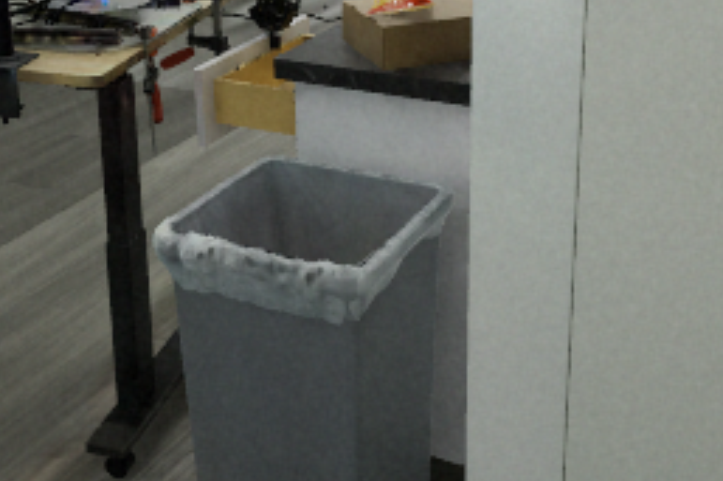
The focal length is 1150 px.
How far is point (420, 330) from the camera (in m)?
1.91
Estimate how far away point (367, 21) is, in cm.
205.5
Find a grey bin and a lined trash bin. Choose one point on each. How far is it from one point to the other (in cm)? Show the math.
Grey bin: at (361, 392), depth ≈ 172.7 cm
Lined trash bin: at (254, 229), depth ≈ 202.8 cm
Offset across the image ≈ 27.1 cm
Depth offset = 202.8 - 172.7 = 30.1 cm
Total distance = √(offset across the image² + depth offset²) = √(27.1² + 30.1²) = 40.5 cm
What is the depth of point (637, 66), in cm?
115.0
